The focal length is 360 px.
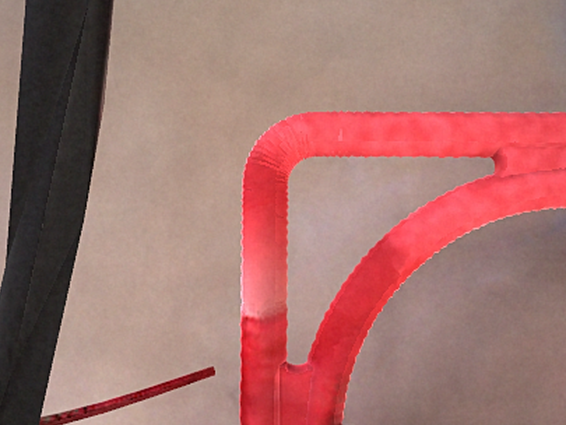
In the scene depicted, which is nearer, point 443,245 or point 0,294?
point 0,294

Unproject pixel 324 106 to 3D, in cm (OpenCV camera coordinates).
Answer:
(3.6, -8.7, 30.5)

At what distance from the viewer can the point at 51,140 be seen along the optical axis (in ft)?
0.099

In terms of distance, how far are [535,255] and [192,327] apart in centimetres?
28.2

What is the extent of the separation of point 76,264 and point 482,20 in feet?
1.342

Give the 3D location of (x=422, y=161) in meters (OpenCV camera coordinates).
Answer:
(0.111, -0.040, 0.283)

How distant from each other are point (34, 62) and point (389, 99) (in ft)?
0.967

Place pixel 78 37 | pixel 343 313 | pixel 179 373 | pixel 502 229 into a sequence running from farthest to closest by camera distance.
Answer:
pixel 179 373, pixel 502 229, pixel 343 313, pixel 78 37

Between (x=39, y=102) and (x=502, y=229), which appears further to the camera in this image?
(x=502, y=229)

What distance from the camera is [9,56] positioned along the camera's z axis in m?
0.385

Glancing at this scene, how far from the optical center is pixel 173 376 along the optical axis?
12.48 inches

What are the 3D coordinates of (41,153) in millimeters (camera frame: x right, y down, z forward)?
(-20, -5, 30)

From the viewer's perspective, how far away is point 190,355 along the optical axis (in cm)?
31.5

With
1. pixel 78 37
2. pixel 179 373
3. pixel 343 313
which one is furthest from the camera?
pixel 179 373

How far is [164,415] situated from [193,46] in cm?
33.1

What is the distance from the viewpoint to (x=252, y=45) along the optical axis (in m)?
0.324

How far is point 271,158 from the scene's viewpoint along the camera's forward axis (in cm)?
17.6

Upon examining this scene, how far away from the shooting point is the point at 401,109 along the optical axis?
11.41 inches

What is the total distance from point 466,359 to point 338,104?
225 mm

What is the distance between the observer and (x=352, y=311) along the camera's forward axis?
0.552 feet

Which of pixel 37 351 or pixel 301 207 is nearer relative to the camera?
pixel 37 351

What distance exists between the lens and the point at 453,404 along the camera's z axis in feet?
0.862

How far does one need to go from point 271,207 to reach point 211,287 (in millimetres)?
166
